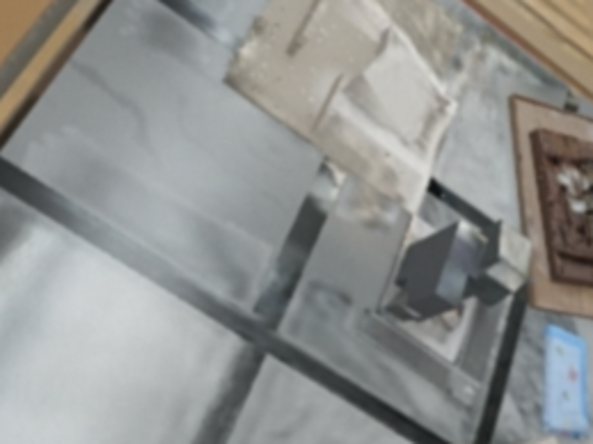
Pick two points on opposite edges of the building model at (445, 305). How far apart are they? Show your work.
Actual size ≈ 37.6 cm
Endpoints: (413, 370), (484, 229)
Apparent size = √((484 - 413)² + (370 - 229)²) = 158 px
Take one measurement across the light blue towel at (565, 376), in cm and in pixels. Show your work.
Actual size ≈ 26.5 cm
Endpoints: (565, 329), (565, 437)
Apparent size = 437 - 329 = 108 px
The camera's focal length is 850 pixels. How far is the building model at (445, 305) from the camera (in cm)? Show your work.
Distance = focal length · actual size / apparent size = 850 · 37.6 / 158 = 202.3 cm
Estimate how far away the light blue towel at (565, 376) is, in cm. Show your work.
Distance = focal length · actual size / apparent size = 850 · 26.5 / 108 = 208.6 cm
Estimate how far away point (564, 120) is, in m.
2.493
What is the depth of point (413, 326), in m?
1.970
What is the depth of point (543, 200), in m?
2.303
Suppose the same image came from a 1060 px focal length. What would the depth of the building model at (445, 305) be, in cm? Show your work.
Distance = focal length · actual size / apparent size = 1060 · 37.6 / 158 = 252.3 cm
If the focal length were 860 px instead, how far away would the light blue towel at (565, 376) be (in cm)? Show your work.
Distance = focal length · actual size / apparent size = 860 · 26.5 / 108 = 211.0 cm
